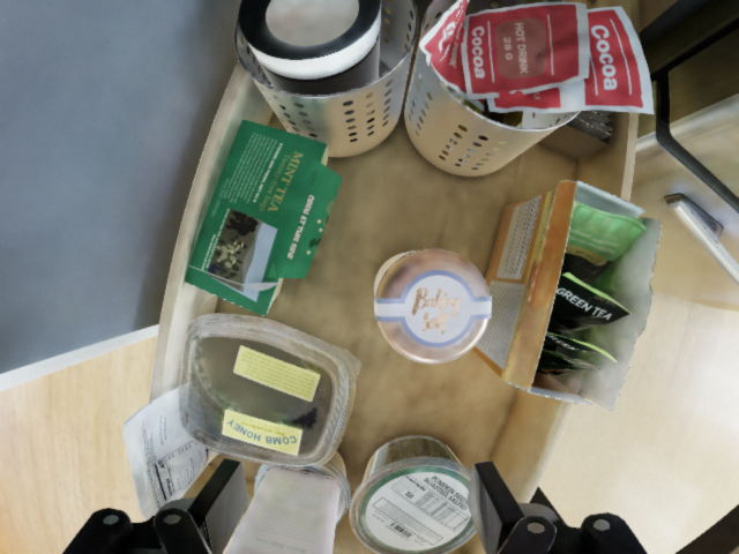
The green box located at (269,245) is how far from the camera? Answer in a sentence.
The green box located at (269,245) sits about 249mm away.

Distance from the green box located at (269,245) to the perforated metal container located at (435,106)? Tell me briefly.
Best guess: 145mm.

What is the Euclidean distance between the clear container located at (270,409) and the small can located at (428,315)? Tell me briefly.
Around 161mm.

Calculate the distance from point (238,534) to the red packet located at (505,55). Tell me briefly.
Best guess: 347mm.

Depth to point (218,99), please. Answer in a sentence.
The depth is 278mm.

